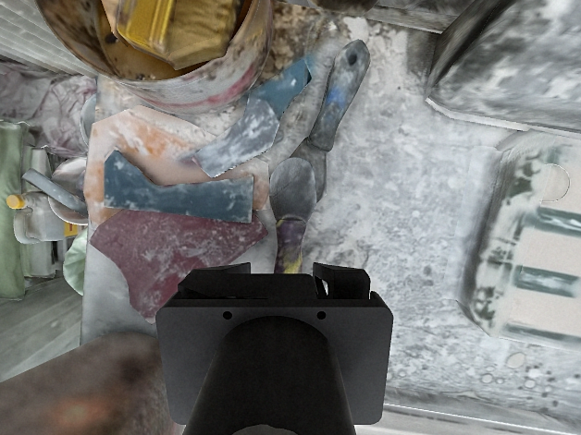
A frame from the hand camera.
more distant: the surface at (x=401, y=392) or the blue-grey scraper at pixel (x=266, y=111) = the surface at (x=401, y=392)
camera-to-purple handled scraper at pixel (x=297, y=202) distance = 0.25 m
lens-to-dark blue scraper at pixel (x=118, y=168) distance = 0.24 m
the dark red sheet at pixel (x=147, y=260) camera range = 0.26 m
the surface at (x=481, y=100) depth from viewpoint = 0.23 m
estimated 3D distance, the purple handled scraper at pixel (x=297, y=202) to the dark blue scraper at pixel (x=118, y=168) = 0.20 m
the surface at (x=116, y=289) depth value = 0.28 m
